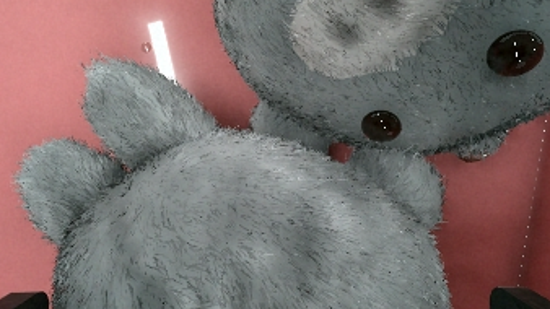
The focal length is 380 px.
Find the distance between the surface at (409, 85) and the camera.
~8.1 centimetres
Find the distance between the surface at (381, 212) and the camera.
~8.3 centimetres
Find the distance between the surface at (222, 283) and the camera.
~6.6 centimetres
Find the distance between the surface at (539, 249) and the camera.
~13.4 centimetres
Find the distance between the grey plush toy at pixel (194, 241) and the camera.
~7.0 centimetres
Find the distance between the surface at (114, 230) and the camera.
~7.5 centimetres
